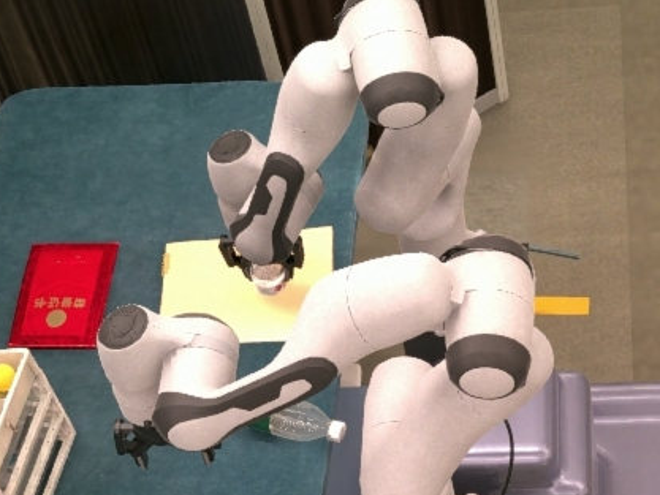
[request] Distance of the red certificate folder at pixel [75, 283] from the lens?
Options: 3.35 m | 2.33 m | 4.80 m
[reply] 3.35 m
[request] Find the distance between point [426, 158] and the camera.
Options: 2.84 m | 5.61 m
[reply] 2.84 m
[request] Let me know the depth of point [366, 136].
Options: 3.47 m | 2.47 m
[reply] 3.47 m
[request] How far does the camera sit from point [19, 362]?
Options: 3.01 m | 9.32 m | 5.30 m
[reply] 3.01 m
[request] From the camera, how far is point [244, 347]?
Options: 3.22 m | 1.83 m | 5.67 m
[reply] 3.22 m
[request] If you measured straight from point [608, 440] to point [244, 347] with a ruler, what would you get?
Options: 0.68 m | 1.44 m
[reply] 0.68 m
